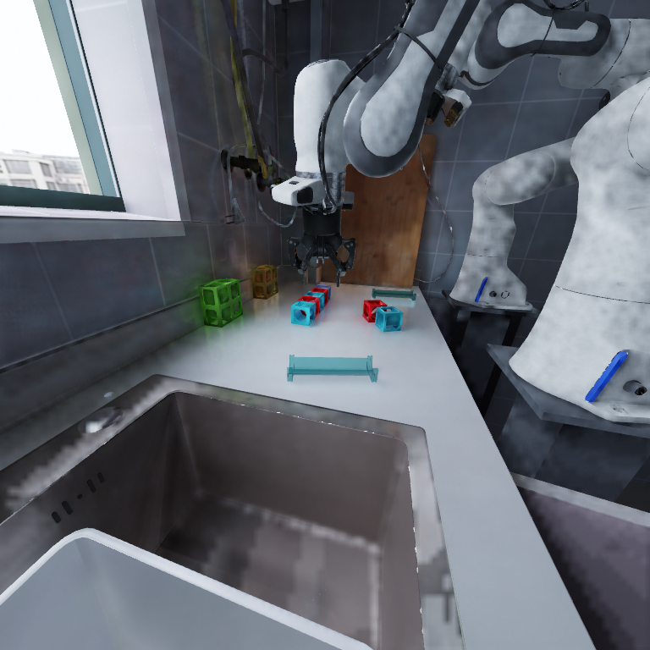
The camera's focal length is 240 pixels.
> Which of these two is further from the camera: the spot at pixel [204, 386], the turquoise cube seen at [305, 305]?
turquoise cube seen at [305, 305]
> the green block seen at [220, 298] or the translucent teal holder seen at [311, 362] nearer to camera
translucent teal holder
> How far is the spot at pixel [144, 230] from me, looking through this camera, in inches? Digits only.
15.8
> I'd like to know which is nearer the camera: the long yellow strip seen at [234, 75] or the spot at pixel [375, 410].
spot at pixel [375, 410]
> What's the length of the vector from the translucent teal holder seen at [311, 362] to the long yellow strip seen at [234, 75], in inches? Digits only.
25.0
> How much distance lies between the green block seen at [220, 298] and the turquoise cube seen at [305, 305], point to point, in inches? Digits only.
7.4
> How much distance separates the camera from the spot at pixel [195, 514], in inches? Digits only.
15.0
> In the actual world, the spot at pixel [336, 173] is how far from the spot at pixel [204, 386], in inches? Digits only.
15.5
